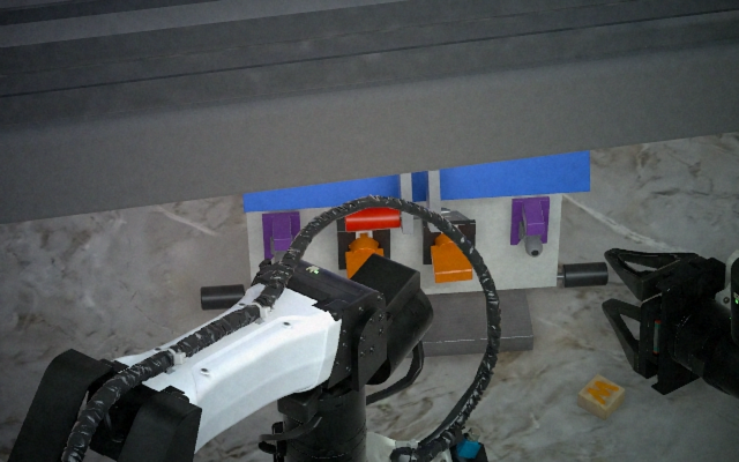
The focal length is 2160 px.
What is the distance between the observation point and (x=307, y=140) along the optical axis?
0.646 meters

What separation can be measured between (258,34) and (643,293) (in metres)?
1.097

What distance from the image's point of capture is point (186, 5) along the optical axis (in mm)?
622

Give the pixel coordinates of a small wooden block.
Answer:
(602, 399)

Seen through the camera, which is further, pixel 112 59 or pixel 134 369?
pixel 134 369

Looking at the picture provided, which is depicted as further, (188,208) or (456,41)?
(188,208)

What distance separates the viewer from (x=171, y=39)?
61.7cm

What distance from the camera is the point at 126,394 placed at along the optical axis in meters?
1.218

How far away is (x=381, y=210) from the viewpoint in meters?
1.537

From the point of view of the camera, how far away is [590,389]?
179.1 centimetres

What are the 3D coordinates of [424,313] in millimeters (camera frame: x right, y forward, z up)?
(38, 1487, -57)

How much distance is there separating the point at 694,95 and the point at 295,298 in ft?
2.330

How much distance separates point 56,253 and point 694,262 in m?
0.592

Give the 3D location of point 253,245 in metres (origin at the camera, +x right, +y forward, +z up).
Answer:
(-0.093, 1.730, -0.012)

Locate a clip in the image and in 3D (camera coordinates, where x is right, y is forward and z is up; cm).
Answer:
(529,215), at (12.6, 170.2, 1.2)

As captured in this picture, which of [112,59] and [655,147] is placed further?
[655,147]

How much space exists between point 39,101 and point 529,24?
0.147 metres

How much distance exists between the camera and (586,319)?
187.1 cm

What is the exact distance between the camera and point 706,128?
0.671 meters
